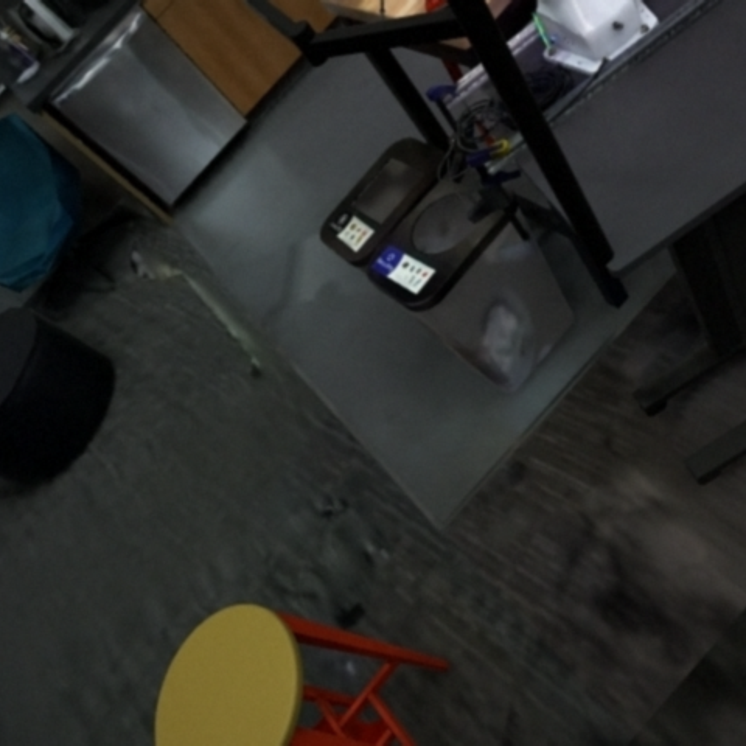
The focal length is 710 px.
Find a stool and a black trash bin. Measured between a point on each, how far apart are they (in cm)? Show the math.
Stool: at (258, 676), depth ≈ 125.5 cm
Black trash bin: at (348, 226), depth ≈ 201.5 cm
Difference across the image ≈ 95.4 cm
Depth difference = 201.5 - 125.5 = 76.0 cm
Total distance = √(difference across the image² + depth difference²) = √(95.4² + 76.0²) = 122.0 cm
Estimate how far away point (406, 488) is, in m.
2.153
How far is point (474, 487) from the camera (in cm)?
203.3
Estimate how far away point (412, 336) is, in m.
2.462
